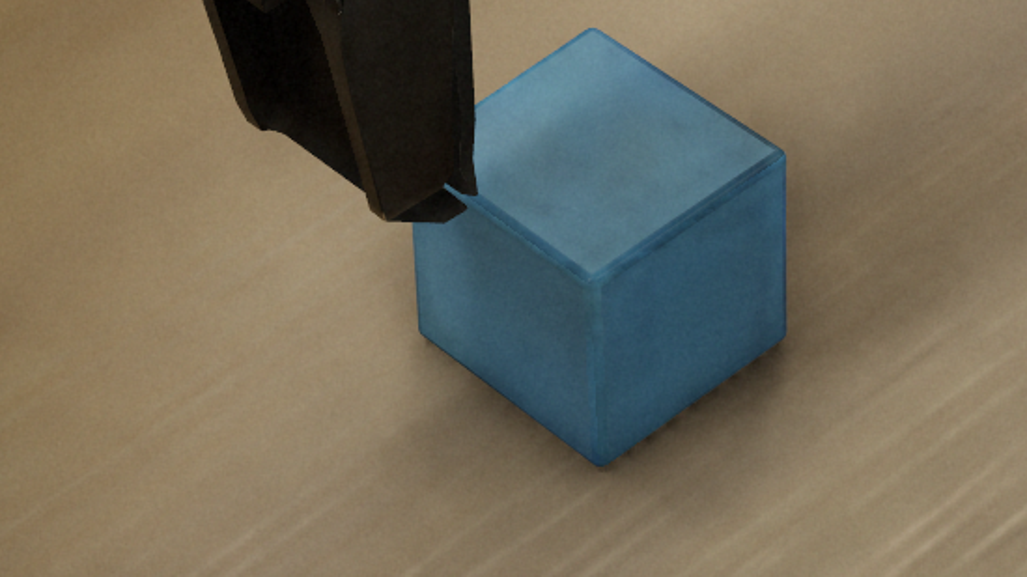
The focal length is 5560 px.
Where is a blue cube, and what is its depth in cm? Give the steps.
Position in the image: (602, 254)
Edge pixels: (499, 393), (716, 106)
Size in the image = √((716 − 499)² + (393 − 106)²) = 360 px
Real size ≈ 4.0 cm
Depth = focal length × real size ÷ size in the image = 5560 × 4.0 ÷ 360 = 61.8 cm
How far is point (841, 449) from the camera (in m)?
0.609
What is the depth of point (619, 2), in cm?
66.6
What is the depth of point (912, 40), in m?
0.659
